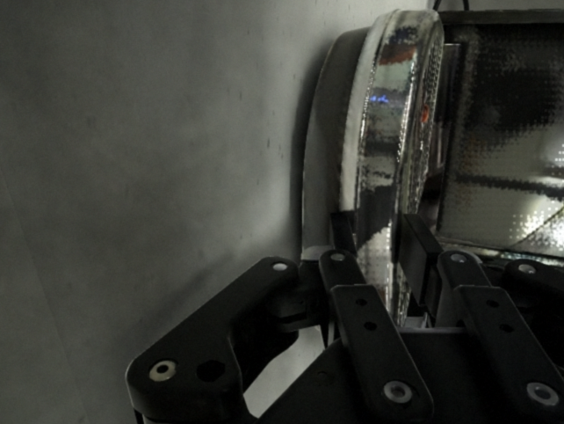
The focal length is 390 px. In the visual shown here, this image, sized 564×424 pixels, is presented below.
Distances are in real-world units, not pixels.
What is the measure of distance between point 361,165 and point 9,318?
0.388 ft

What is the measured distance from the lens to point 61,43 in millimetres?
73

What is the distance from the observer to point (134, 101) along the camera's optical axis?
0.090 metres

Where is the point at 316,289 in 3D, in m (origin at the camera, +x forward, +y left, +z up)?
(0.118, -0.011, -0.024)

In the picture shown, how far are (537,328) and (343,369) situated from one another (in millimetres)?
78

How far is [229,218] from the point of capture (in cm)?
13.4

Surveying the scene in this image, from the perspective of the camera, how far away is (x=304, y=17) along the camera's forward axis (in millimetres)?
165

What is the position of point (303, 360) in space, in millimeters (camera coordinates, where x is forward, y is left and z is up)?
(235, -13, -91)

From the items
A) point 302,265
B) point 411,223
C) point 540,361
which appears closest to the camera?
point 540,361

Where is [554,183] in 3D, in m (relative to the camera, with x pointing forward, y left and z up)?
(0.265, -0.189, 0.020)

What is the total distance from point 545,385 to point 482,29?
0.253m

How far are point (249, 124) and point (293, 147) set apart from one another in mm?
42

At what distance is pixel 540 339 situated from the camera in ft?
0.383

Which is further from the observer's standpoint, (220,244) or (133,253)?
(220,244)

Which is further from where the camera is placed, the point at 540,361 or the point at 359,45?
the point at 359,45

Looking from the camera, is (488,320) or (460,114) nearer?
(488,320)

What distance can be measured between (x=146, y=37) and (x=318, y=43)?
0.366ft

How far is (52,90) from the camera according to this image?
0.072 meters

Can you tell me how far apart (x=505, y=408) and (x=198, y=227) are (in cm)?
8.8

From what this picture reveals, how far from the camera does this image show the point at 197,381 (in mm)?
77

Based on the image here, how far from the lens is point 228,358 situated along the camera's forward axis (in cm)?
8.3

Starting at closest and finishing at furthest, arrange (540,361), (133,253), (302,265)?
(540,361) < (133,253) < (302,265)

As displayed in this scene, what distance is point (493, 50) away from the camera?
0.838 ft
